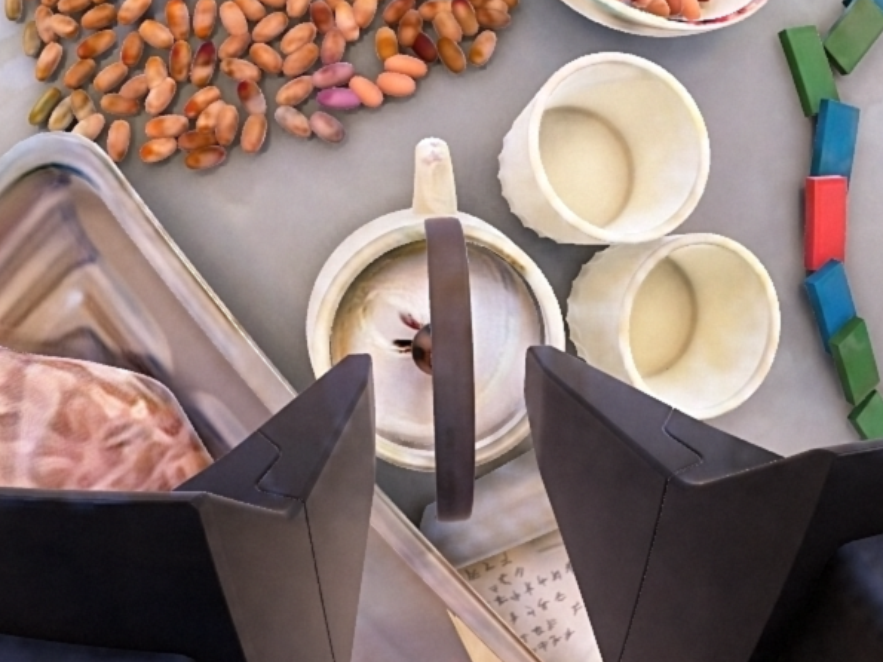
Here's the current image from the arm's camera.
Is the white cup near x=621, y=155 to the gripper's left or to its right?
Right.
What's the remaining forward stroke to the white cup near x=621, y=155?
Around 6.5 inches.
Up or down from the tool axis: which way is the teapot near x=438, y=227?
Up.
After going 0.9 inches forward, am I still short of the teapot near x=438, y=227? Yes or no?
Yes.
